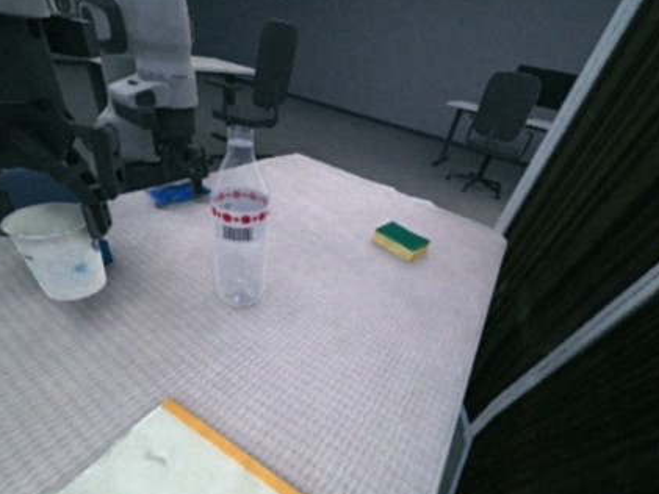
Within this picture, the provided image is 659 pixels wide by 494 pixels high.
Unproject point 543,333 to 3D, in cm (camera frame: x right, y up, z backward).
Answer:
(55.9, -23.1, -77.7)

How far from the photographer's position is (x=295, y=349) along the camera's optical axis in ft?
1.19

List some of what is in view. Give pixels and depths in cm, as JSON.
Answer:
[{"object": "white paper cup", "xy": [52, 225], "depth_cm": 30.4}, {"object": "blue packet", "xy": [162, 194], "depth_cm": 58.2}, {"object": "clear plastic bottle", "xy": [243, 225], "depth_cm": 33.2}]

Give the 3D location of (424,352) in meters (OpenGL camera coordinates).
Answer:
(0.128, -0.144, -0.395)

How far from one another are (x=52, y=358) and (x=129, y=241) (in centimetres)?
22.6

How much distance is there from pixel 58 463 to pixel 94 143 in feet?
0.85

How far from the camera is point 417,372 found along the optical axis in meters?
0.36

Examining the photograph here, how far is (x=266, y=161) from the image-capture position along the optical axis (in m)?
0.92

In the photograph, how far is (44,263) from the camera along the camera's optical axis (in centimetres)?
26.6

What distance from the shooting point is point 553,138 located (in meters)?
0.94

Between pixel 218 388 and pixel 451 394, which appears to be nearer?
pixel 218 388

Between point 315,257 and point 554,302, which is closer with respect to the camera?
point 315,257

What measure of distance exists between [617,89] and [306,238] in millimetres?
868

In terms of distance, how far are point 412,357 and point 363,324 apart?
77 millimetres

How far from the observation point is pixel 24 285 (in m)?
0.38

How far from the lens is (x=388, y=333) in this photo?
0.41m

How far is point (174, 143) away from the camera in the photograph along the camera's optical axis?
22.58 inches

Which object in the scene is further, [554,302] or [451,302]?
[554,302]
